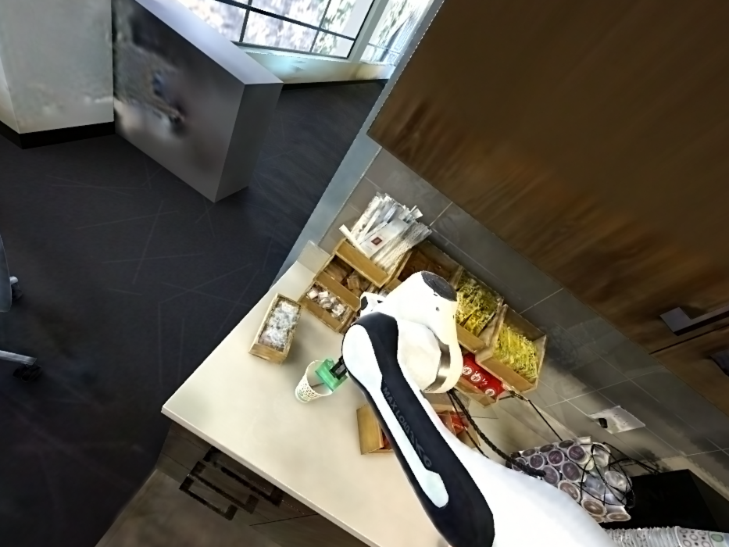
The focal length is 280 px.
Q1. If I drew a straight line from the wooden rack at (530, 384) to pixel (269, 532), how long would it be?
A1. About 1073 mm.

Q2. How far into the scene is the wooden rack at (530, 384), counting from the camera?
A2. About 805 mm.

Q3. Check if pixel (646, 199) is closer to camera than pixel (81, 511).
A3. Yes.

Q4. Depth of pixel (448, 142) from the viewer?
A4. About 410 mm.

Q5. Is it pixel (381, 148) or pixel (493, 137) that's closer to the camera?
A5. Pixel (493, 137).

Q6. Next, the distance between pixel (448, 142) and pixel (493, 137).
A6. About 57 mm.

